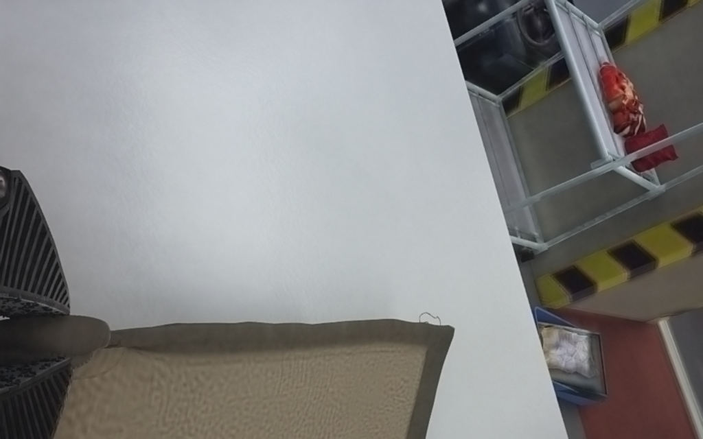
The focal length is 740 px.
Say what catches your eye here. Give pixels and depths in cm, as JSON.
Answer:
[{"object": "rack", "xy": [587, 59], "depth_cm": 194.2}, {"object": "snack bag", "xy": [619, 97], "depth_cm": 189.3}]

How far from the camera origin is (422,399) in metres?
0.33

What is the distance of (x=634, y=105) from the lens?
6.272 ft

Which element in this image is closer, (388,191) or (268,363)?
(268,363)

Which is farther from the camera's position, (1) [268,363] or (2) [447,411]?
(2) [447,411]

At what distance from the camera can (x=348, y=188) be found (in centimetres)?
42.3

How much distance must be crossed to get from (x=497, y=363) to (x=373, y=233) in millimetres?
116

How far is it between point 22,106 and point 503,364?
0.31 metres

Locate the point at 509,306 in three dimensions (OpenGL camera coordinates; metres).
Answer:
(0.104, -0.058, -0.491)

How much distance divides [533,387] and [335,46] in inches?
9.93

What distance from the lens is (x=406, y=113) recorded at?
19.82 inches

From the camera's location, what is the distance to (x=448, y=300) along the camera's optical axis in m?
0.45

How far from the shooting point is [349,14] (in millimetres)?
505

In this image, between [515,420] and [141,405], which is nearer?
[141,405]

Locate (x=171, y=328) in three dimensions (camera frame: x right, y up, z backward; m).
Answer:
(-0.055, -0.033, -0.226)

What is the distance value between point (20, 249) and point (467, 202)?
38.3cm

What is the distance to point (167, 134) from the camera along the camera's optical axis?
0.34 m

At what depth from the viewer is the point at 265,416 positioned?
0.26 meters
